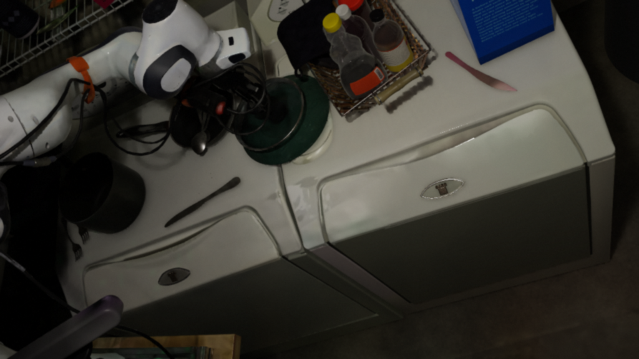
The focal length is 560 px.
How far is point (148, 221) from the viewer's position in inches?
56.24

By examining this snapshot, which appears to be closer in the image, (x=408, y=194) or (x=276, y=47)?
(x=408, y=194)

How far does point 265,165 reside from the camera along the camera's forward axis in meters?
1.348

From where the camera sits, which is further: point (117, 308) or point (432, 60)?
point (432, 60)

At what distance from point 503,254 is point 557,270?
361mm

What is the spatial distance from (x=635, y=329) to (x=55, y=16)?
6.124ft

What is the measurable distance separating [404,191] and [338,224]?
6.57 inches

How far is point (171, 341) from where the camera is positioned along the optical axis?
1316 millimetres

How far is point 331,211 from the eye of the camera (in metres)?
1.274

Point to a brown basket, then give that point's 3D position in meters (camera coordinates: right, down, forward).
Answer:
(391, 88), at (0.141, -0.178, 1.104)

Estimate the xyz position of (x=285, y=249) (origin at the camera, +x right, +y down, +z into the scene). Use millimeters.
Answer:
(-80, 164, 1319)

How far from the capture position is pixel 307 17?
1331 millimetres

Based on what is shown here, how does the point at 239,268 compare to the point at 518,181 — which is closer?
the point at 518,181

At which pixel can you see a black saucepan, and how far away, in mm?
[97, 206], 1520 mm

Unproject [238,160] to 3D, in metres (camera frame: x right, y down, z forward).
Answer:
(-0.200, -0.047, 1.388)

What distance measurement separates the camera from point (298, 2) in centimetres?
141.4

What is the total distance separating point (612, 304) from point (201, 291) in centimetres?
125.2

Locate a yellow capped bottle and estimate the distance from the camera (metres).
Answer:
(361, 67), 1.203 metres

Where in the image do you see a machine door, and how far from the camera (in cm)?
(492,181), 117.0 cm

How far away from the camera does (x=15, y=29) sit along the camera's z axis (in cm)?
139.9

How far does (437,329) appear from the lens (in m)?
1.934
